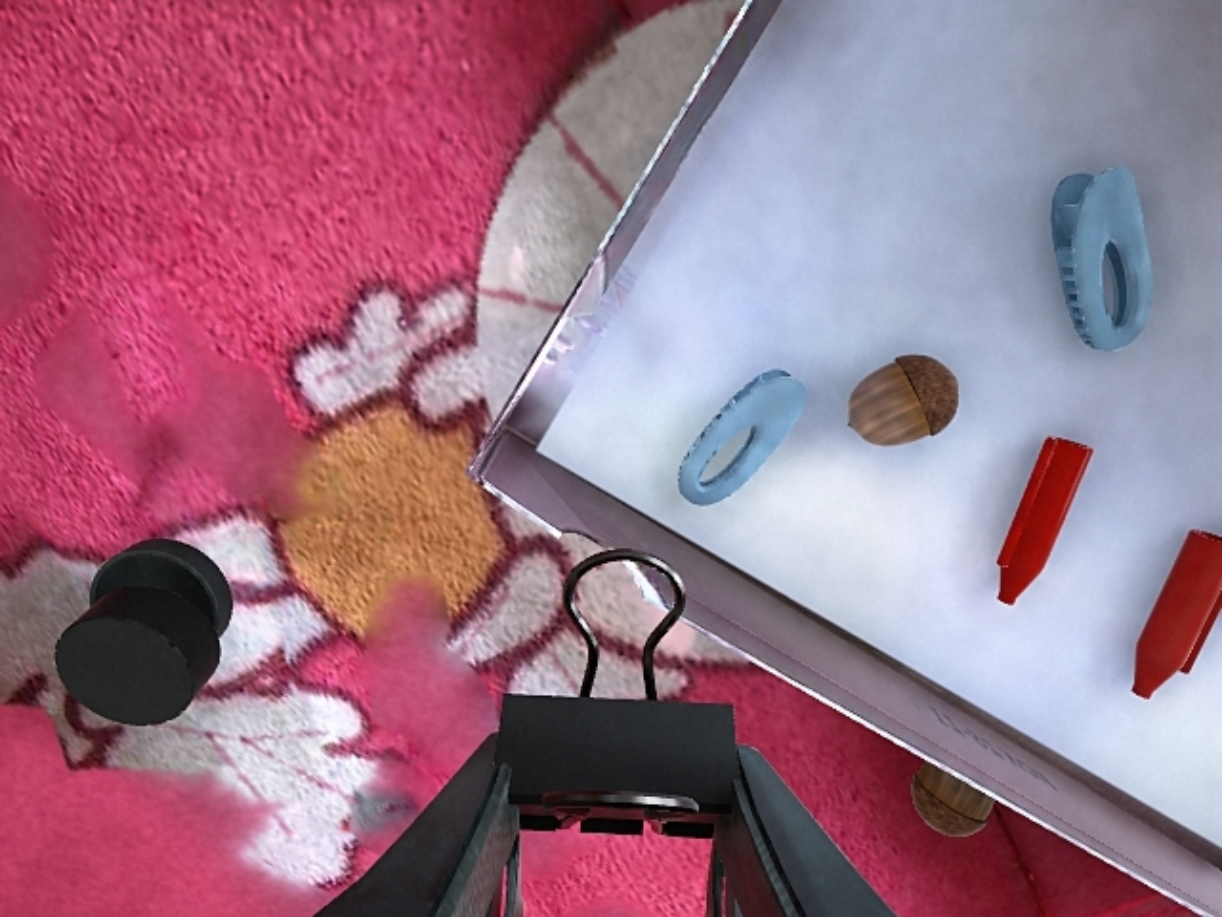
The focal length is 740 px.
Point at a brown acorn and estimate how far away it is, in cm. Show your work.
Location: (904, 405)
Endpoints: (891, 363), (915, 441)
Apparent size = √((915 - 891)² + (441 - 363)²) = 82 px
True size ≈ 1.7 cm
Depth = focal length × true size / apparent size = 740 × 1.7 / 82 = 15.3 cm
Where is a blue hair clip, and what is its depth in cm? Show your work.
Location: (779, 398)
Endpoints: (685, 500), (793, 378)
Apparent size = √((793 - 685)² + (500 - 378)²) = 163 px
True size ≈ 3.7 cm
Depth = focal length × true size / apparent size = 740 × 3.7 / 163 = 16.8 cm
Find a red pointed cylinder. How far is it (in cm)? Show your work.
Location: (1062, 467)
Endpoints: (1006, 603), (1070, 441)
Apparent size = √((1070 - 1006)² + (603 - 441)²) = 174 px
True size ≈ 4.0 cm
Depth = focal length × true size / apparent size = 740 × 4.0 / 174 = 17.0 cm
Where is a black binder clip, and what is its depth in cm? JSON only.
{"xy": [695, 767], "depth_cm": 8.7}
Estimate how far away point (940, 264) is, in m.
0.160
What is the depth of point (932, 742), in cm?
16.2
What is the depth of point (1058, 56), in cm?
14.9
